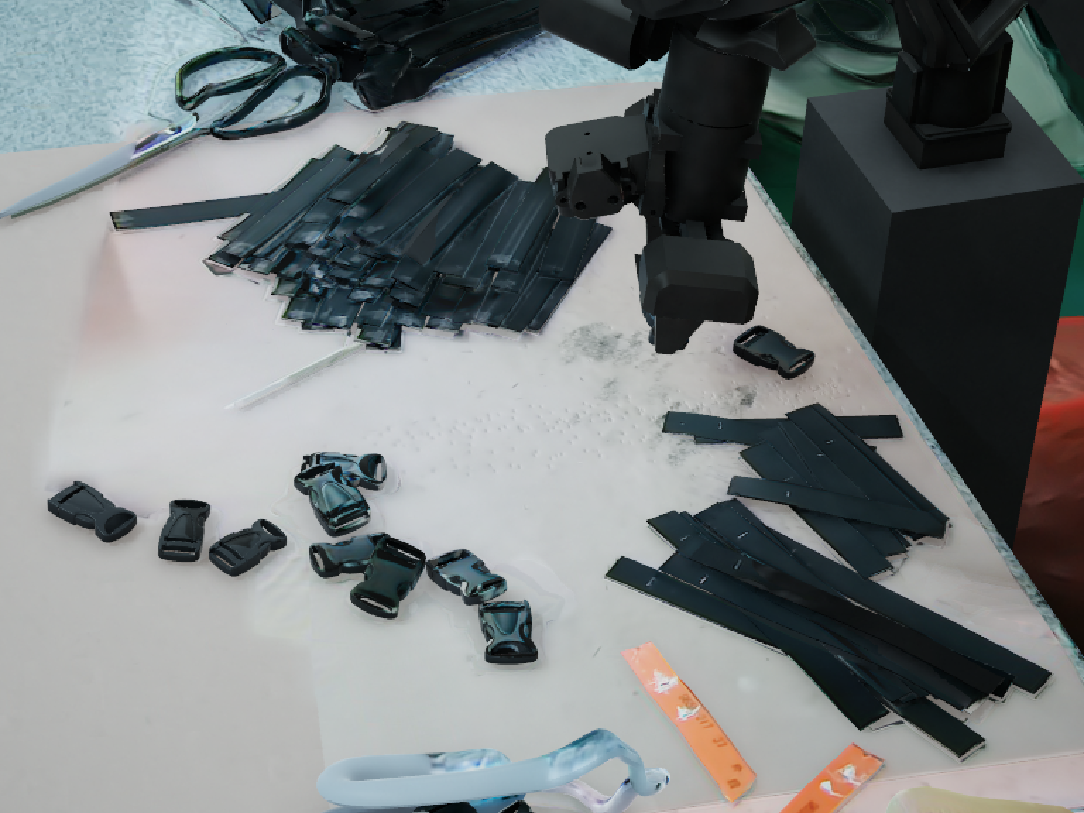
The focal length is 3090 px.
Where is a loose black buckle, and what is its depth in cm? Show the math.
Position in the image: (185, 532)
Opposite edges: (163, 526), (204, 535)
Apparent size = √((204 − 163)² + (535 − 526)²) = 42 px
True size ≈ 2.3 cm
Distance from the camera = focal length × true size / apparent size = 3090 × 2.3 / 42 = 169.2 cm
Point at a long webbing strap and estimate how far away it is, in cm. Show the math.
Position in the image: (896, 688)
Opposite edges: (641, 563), (980, 743)
Apparent size = √((980 − 641)² + (743 − 563)²) = 384 px
True size ≈ 21.6 cm
Distance from the camera = focal length × true size / apparent size = 3090 × 21.6 / 384 = 173.8 cm
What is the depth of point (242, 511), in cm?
171.5
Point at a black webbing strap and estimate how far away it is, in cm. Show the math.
Position in the image: (915, 522)
Opposite edges: (729, 482), (946, 527)
Apparent size = √((946 − 729)² + (527 − 482)²) = 222 px
True size ≈ 12.4 cm
Distance from the camera = focal length × true size / apparent size = 3090 × 12.4 / 222 = 172.6 cm
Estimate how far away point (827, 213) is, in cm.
208.8
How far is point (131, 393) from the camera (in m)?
1.79
